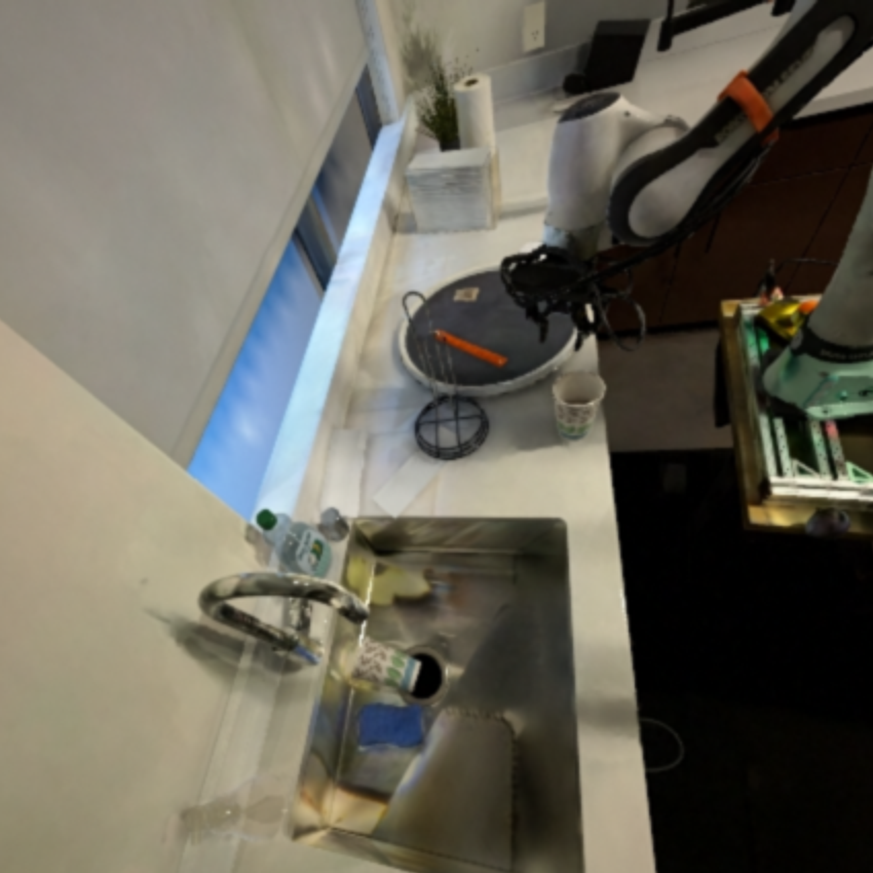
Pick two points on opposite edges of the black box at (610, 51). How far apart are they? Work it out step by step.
True span ~ 17.8 cm
Edge pixels: (589, 45), (638, 60)
Apparent span = sqrt((638 - 589)**2 + (60 - 45)**2) = 51 px
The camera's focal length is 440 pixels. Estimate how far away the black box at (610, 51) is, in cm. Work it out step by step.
Distance from the camera = focal length * true span / apparent span = 440 * 17.8 / 51 = 153.6 cm
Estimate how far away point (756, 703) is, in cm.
127.3
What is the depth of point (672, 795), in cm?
122.2
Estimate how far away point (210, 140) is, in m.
0.761
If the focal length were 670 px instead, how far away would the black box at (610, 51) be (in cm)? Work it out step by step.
Distance from the camera = focal length * true span / apparent span = 670 * 17.8 / 51 = 233.8 cm
